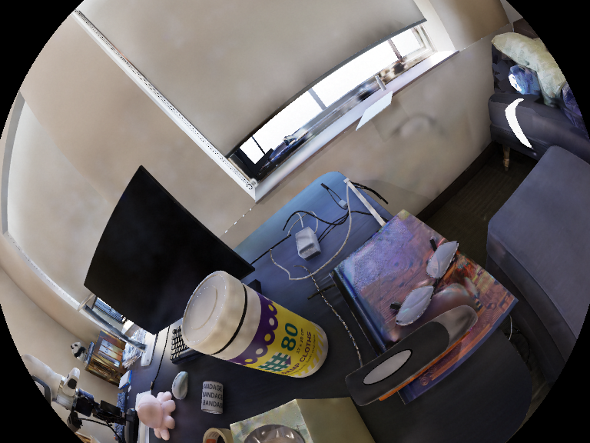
### So how far is point 97,170 from the wipes canister at 238,323? Round it.
93 centimetres

### So how far is the black computer monitor at 150,255 from point 216,14? Round it.
83 centimetres

### So how far is the bandage roll at 209,404 from the white power adapter at 309,244? Round it.
43 centimetres

### So how far is the glasses at 417,300 from point 156,391? Round it.
90 centimetres

### So how far is point 358,384 from point 209,127? Round it.
83 centimetres

### So how far is point 104,181 from point 290,187? Round it.
82 centimetres

### How far from the camera would you say the wipes canister at 238,323 is? Round it.
20 centimetres

